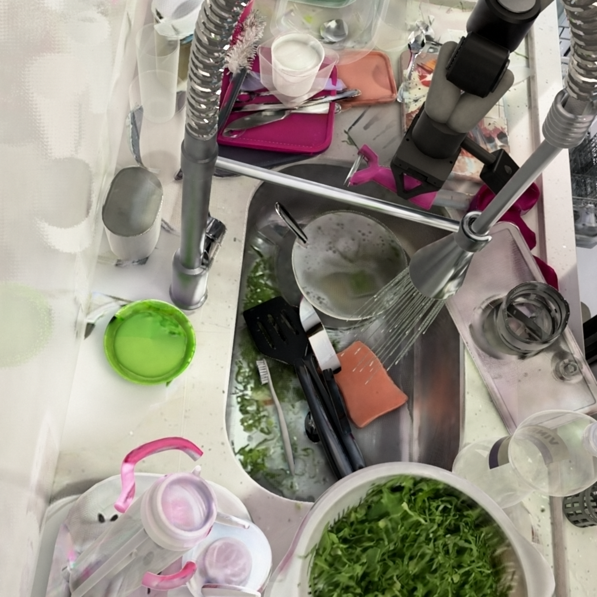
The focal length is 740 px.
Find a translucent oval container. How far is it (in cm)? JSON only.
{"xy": [129, 196], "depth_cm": 86.0}
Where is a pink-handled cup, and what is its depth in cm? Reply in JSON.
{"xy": [126, 561], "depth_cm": 61.8}
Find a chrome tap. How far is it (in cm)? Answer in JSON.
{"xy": [444, 267], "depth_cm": 69.4}
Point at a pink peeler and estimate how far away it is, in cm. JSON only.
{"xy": [381, 176], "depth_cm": 95.5}
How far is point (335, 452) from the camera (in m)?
1.020
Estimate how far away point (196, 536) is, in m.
0.572
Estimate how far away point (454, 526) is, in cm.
73.6
